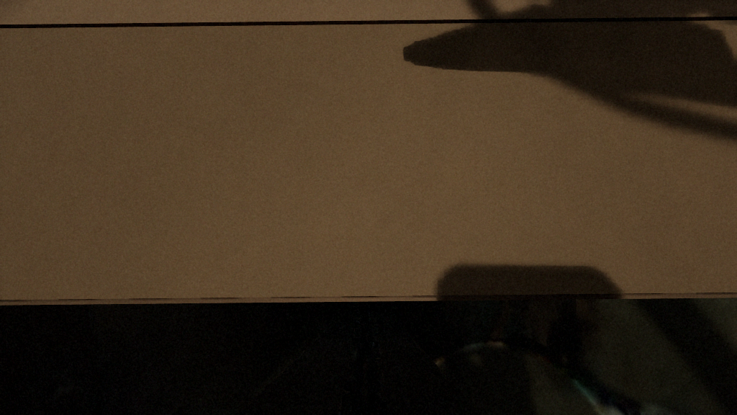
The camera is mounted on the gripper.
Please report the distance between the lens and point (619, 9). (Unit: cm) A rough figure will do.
7
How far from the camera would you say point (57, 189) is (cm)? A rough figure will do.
6
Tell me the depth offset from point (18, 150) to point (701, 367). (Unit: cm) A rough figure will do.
23
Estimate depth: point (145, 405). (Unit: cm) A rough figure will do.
28
